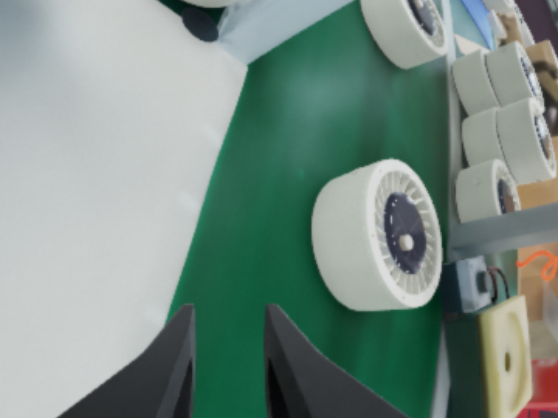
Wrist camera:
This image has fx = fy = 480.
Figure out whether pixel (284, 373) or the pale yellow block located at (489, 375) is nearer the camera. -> pixel (284, 373)
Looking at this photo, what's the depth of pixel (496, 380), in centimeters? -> 55.1
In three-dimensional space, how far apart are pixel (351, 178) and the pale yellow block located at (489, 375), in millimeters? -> 336
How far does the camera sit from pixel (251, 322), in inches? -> 14.4
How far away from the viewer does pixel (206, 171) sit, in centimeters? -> 36.0
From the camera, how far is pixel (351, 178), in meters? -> 0.433
